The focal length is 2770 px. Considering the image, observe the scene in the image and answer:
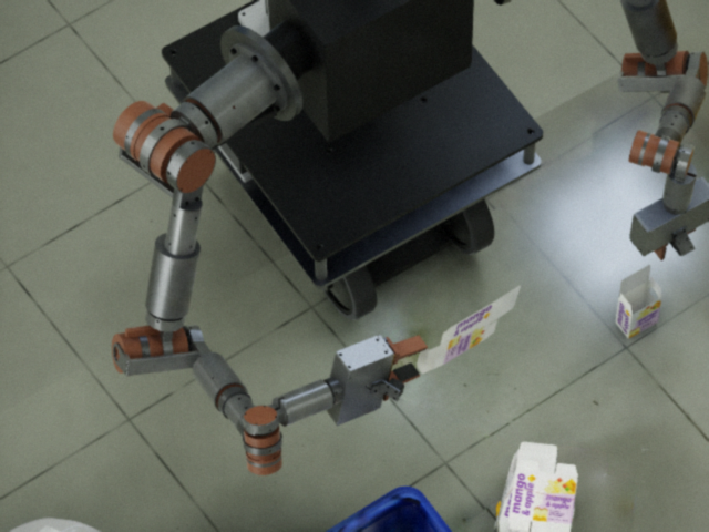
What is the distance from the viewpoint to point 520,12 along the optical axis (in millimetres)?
5388

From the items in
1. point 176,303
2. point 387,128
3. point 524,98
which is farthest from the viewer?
point 524,98

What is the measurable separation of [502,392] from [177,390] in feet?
1.91

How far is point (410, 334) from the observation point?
5020 mm

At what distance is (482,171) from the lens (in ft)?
15.59

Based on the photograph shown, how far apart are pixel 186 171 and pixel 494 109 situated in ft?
2.35

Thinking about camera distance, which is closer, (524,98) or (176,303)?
(176,303)

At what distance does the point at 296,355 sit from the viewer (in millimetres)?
5001

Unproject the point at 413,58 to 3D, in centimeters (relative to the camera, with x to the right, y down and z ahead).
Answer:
(9.7, -34.0, 453.8)

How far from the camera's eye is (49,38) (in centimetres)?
537.1

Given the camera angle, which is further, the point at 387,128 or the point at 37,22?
the point at 37,22

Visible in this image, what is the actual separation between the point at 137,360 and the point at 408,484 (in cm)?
63.0

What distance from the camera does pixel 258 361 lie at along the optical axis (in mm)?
4995

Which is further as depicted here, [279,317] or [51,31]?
[51,31]

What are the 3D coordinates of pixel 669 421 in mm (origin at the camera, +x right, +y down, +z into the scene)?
(560, 276, 4921)

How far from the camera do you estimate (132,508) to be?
15.901 feet

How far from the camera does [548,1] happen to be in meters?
5.40

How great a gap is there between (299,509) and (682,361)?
745mm

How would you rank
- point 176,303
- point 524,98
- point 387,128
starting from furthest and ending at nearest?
point 524,98, point 387,128, point 176,303

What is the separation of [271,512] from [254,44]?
0.90 m

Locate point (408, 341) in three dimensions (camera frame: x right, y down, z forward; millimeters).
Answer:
(85, 121, 4402)

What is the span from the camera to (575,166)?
520.2cm

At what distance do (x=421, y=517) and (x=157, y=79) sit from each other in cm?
110.1
